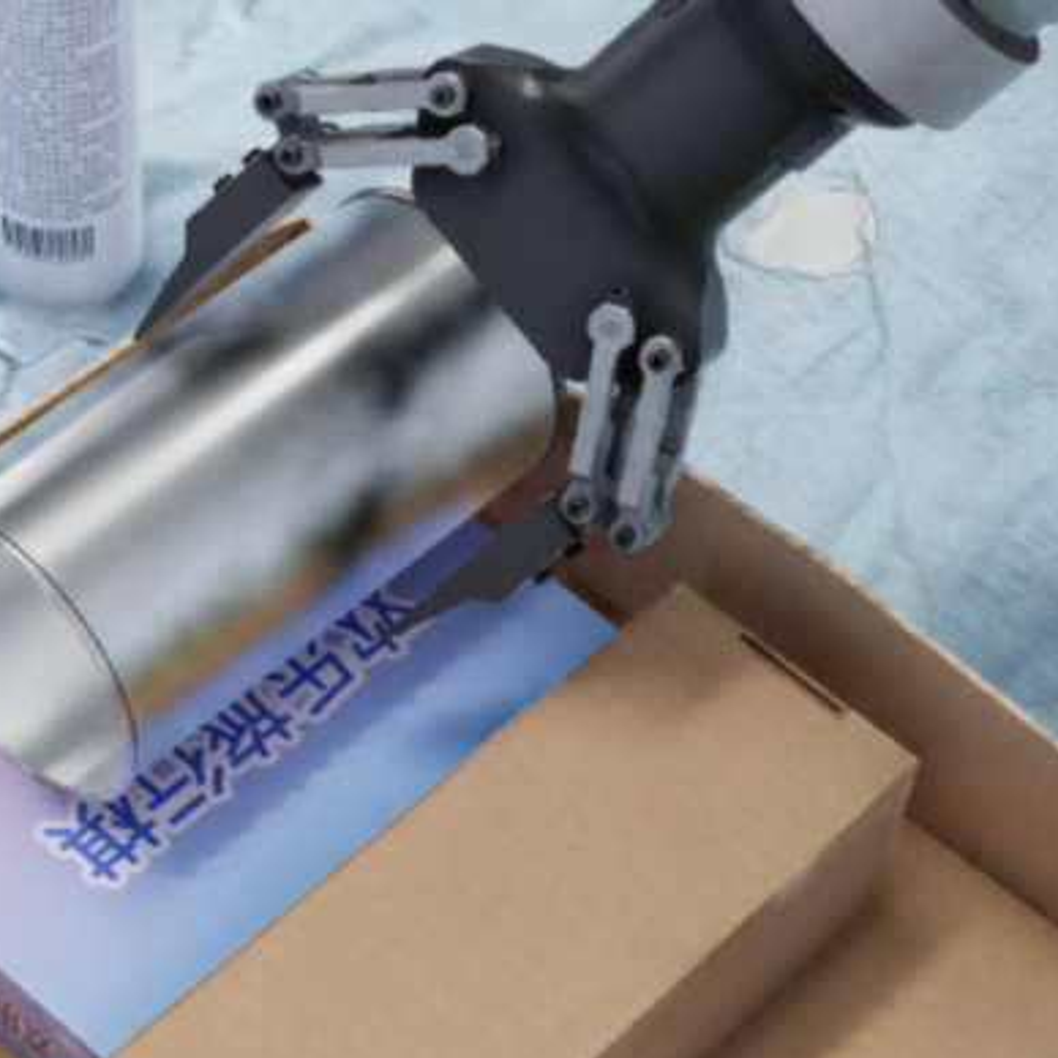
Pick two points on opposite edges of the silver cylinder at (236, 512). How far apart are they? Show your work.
Real size: about 8.0 cm
Edge pixels: (120, 362), (326, 627)
Size in pixels = sqrt((326 - 120)^2 + (627 - 362)^2) = 336 px
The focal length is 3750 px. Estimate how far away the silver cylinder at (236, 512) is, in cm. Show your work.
Depth = focal length * real size / size in pixels = 3750 * 8.0 / 336 = 89.3 cm
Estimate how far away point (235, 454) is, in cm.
87.7
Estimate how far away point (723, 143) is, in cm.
82.8
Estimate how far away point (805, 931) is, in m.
0.924
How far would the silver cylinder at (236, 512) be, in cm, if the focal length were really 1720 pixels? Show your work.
Depth = focal length * real size / size in pixels = 1720 * 8.0 / 336 = 41.0 cm
